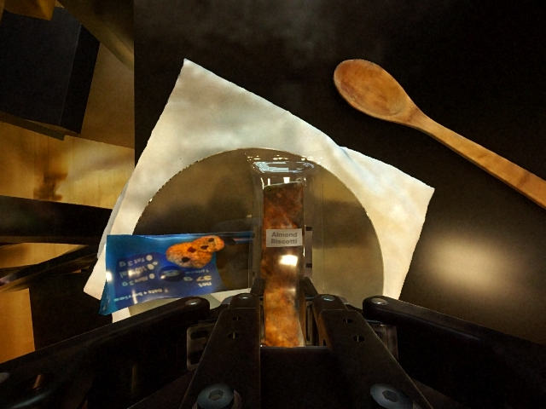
Input: Tell me the along-axis distance from the gripper's tips to the brown spoon located at (391,98).
Output: 76mm
Input: How far left or right of the fingertips is the brown spoon located at (391,98)?
Output: 113mm to the right
